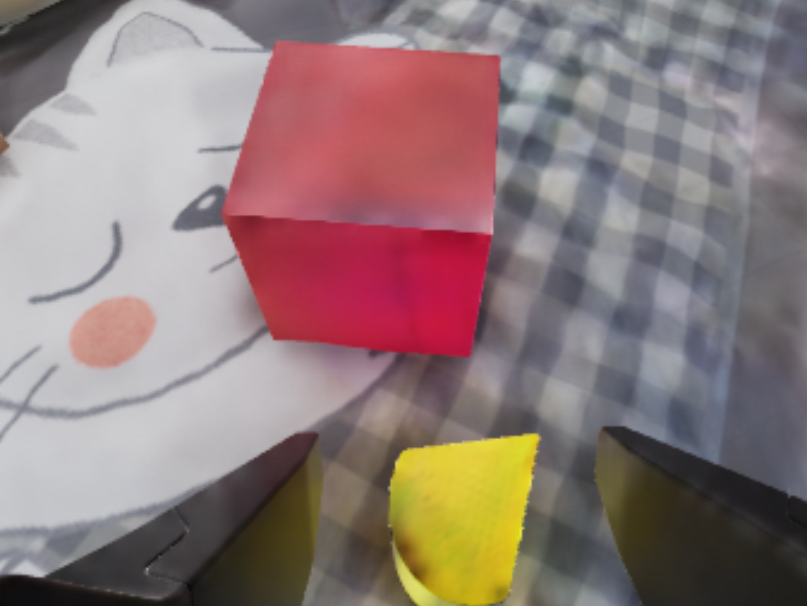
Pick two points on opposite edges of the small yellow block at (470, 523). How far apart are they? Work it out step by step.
Real size ≈ 2.3 cm
Endpoints: (388, 508), (521, 533)
Apparent size = √((521 - 388)² + (533 - 508)²) = 135 px
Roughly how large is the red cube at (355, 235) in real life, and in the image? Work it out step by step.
Real size ≈ 6.8 cm
Endpoints: (348, 347), (368, 45)
Apparent size = √((368 - 348)² + (347 - 45)²) = 303 px
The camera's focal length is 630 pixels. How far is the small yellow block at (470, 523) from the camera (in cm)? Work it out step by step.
Depth = focal length · real size / apparent size = 630 · 2.3 / 135 = 10.7 cm
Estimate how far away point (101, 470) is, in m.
0.141
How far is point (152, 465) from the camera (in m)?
0.141
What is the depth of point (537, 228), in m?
0.173
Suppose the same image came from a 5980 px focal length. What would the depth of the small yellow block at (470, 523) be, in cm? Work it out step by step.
Depth = focal length · real size / apparent size = 5980 · 2.3 / 135 = 101.9 cm
